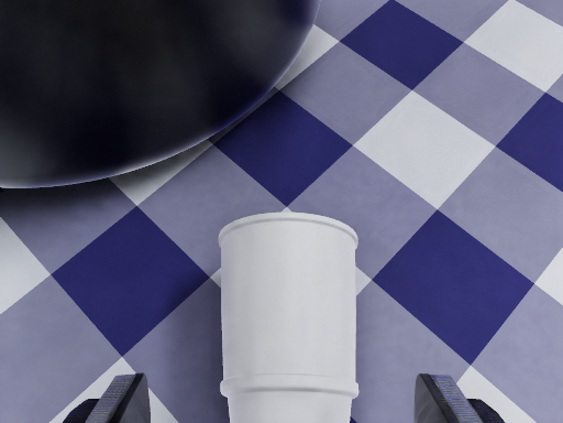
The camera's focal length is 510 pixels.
At what distance from the camera does the white container seen at (285, 378) appear in centimetres? Round it. Spell it out.
thirteen centimetres
what is distance between the white container seen at (285, 378) and pixel (373, 192)
[centimetres] Round it. Spell it out.
nine centimetres
Pixel (266, 343) — depth in centimetres? Round it. Spell it out.
fourteen centimetres
How far away does pixel (231, 42) sit from the point where this was shot in centimetres? Round it. Spell it out.
sixteen centimetres
How far off is pixel (373, 192) from whoever took this picture in centimetres? Round it. Spell it out.
twenty centimetres
I'm trying to tell which is farther from the camera, pixel (449, 291) or pixel (327, 372).
pixel (449, 291)
